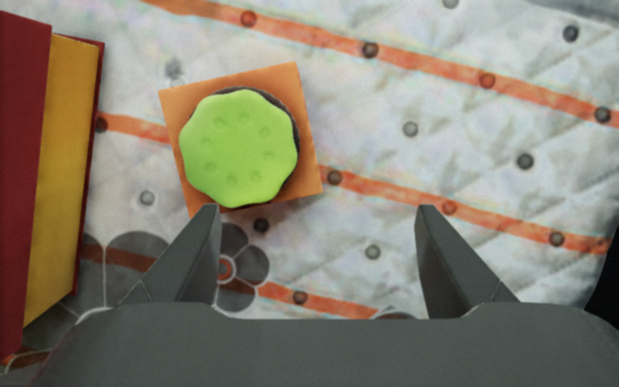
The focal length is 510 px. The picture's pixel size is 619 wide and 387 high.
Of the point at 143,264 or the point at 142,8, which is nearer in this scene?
the point at 142,8

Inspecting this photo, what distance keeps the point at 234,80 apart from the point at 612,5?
0.198 metres

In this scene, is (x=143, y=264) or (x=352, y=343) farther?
(x=143, y=264)

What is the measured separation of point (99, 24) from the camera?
26.1cm

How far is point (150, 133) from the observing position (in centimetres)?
27.0

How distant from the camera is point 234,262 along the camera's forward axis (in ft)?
0.926

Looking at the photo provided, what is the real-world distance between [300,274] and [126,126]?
4.87 inches

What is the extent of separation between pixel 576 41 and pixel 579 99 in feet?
0.098

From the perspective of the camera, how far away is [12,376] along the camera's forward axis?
0.277ft

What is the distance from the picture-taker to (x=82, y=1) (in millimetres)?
259

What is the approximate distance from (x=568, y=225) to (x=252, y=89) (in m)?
0.191

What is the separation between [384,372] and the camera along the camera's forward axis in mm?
30

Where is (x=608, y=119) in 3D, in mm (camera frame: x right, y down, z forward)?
(159, -39, 269)

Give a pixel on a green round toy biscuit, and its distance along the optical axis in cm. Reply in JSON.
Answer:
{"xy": [234, 126], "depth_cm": 19.4}

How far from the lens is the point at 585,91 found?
0.265 meters

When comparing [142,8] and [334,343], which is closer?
[334,343]

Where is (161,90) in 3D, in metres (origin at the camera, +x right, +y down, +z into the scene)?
(-0.062, -0.043, 0.211)

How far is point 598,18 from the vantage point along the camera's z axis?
0.260m
